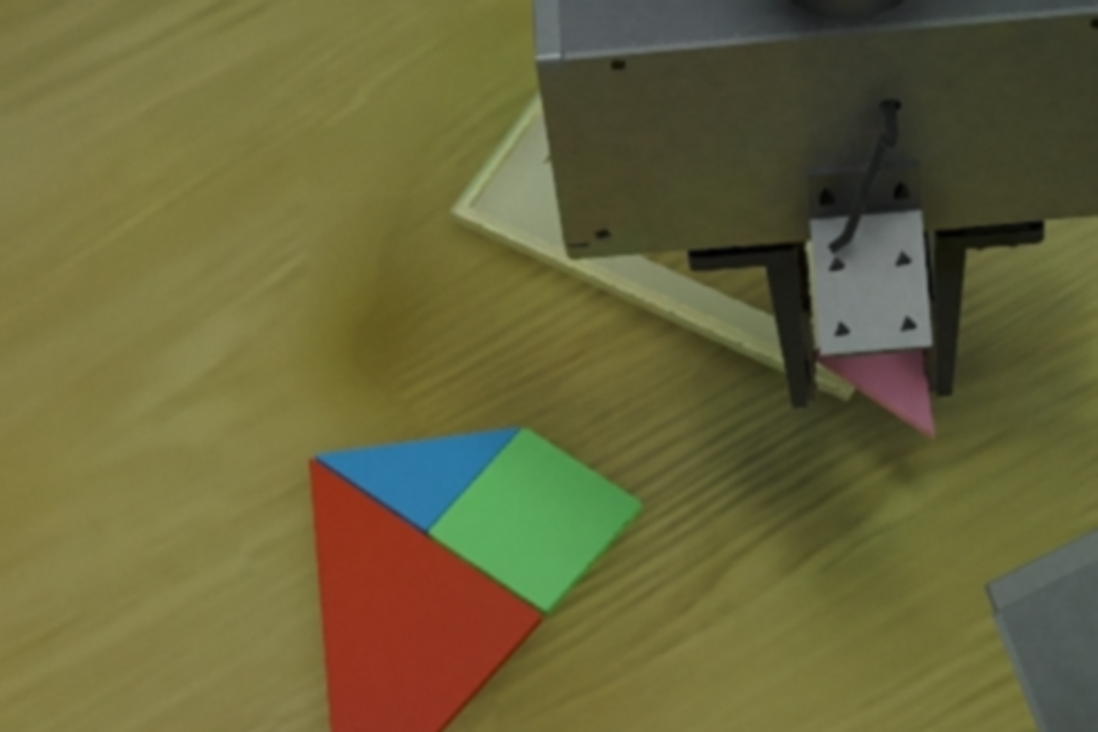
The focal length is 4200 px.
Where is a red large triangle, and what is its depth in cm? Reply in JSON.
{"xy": [391, 589], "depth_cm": 113.8}
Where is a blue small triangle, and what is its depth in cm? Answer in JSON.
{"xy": [422, 473], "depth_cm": 115.6}
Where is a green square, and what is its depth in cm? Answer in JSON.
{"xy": [538, 486], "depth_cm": 114.9}
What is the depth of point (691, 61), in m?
0.97
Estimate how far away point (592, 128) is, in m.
0.99
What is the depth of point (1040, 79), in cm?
98.0
